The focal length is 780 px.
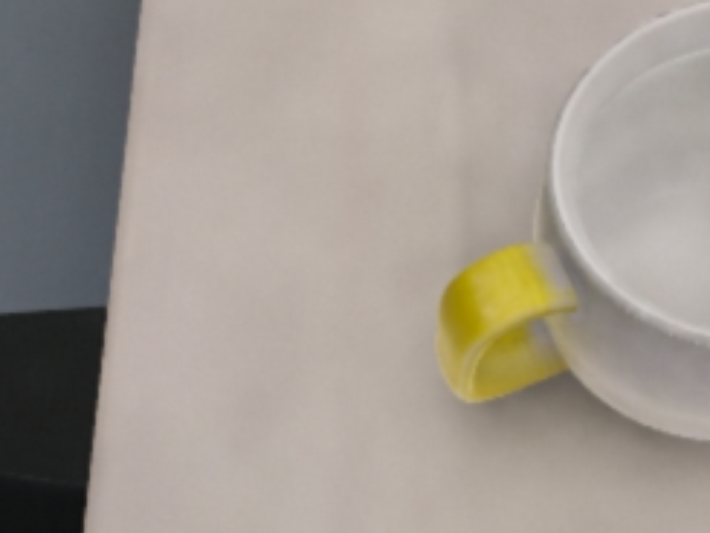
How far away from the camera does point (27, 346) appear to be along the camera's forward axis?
84.4cm

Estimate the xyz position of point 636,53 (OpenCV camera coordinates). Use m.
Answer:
(0.063, -0.048, 0.176)

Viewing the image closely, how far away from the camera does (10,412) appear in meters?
0.820

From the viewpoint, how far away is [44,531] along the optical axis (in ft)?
1.364

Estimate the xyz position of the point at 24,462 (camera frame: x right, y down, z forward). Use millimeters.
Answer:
(-338, 201, 794)

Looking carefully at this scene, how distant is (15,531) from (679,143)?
0.359 meters

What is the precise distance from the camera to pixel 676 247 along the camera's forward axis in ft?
0.779

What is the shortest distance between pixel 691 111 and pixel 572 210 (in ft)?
0.253

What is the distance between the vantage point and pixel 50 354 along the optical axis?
0.832 metres

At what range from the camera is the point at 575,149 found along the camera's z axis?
0.572 feet

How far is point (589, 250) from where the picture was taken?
0.532 ft

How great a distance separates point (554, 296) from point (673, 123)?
0.085 m

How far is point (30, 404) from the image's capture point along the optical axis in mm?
817

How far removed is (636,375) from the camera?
0.175 metres

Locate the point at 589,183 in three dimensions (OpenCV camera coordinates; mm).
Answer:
(71, -25, 236)
